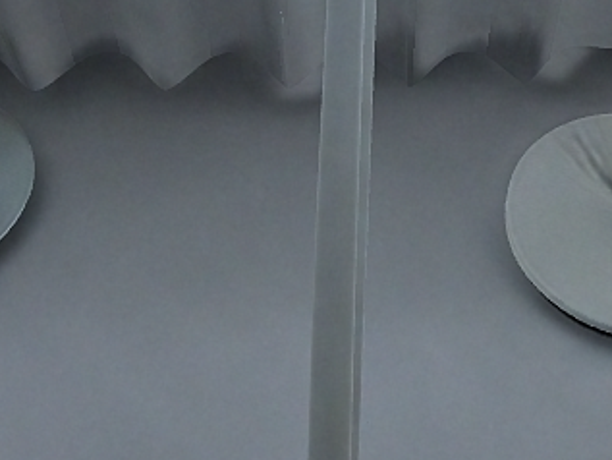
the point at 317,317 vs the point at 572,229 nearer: The point at 317,317.
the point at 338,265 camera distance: 0.151 m.
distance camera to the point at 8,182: 1.192 m.
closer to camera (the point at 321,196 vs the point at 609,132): The point at 321,196.
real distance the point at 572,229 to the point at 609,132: 0.160 m.
